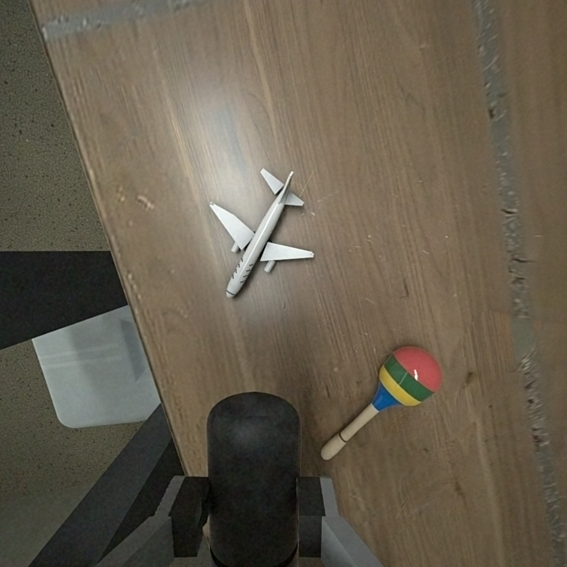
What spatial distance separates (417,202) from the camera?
28.3cm

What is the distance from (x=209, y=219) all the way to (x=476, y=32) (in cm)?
35.5

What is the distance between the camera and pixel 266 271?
0.285m

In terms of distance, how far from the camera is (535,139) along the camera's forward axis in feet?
0.896

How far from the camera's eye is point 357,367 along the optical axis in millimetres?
311

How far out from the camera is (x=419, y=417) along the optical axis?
0.320 meters

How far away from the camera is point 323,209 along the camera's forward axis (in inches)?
11.17

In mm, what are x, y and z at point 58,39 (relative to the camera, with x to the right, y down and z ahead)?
(-243, -264, 260)

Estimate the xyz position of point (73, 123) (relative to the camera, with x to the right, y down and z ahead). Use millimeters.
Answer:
(-237, -181, 271)

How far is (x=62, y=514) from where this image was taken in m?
1.155

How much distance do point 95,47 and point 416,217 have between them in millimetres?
404

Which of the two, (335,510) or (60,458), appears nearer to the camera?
(335,510)

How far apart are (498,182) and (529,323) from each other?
180mm

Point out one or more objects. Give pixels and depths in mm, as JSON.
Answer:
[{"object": "colourful toy maraca", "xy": [408, 364], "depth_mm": 262}, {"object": "white toy airplane", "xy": [241, 241], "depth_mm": 277}]

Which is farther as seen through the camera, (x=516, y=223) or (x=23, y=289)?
(x=23, y=289)

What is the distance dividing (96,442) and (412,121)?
6.021ft

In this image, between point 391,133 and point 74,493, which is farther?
point 74,493

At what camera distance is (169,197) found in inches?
11.10
